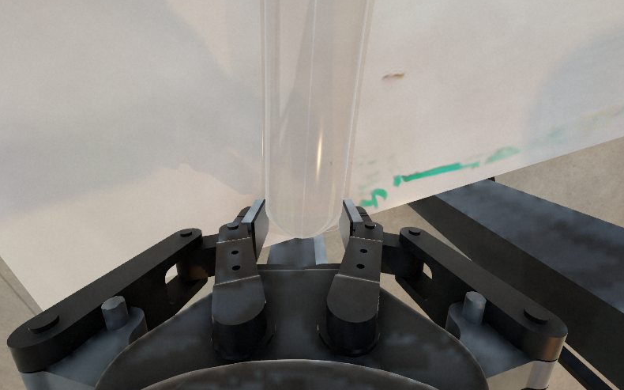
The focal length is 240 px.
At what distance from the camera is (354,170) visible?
0.179 m

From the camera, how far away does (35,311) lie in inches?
43.13

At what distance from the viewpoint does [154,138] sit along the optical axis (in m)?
0.167

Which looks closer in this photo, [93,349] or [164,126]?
[93,349]

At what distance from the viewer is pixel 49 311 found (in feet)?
0.219

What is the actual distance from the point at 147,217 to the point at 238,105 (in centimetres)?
10.9

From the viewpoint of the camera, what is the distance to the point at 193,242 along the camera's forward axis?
10.2 cm

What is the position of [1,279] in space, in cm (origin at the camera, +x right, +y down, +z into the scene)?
(-126.2, 33.7, 104.0)

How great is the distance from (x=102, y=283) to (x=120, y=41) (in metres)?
0.151

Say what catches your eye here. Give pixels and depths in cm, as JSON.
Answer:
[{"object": "clear container", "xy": [325, 187], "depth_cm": 12.0}]

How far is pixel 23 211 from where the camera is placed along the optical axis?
0.181 m

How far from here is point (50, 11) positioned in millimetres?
141

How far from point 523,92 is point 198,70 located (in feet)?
0.728

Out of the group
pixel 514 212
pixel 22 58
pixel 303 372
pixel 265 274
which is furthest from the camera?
pixel 514 212

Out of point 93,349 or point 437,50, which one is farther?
point 437,50

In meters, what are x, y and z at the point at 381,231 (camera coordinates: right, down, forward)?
(0.031, 0.015, 0.109)

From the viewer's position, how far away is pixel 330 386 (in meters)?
0.025

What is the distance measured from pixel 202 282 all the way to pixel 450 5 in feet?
0.694
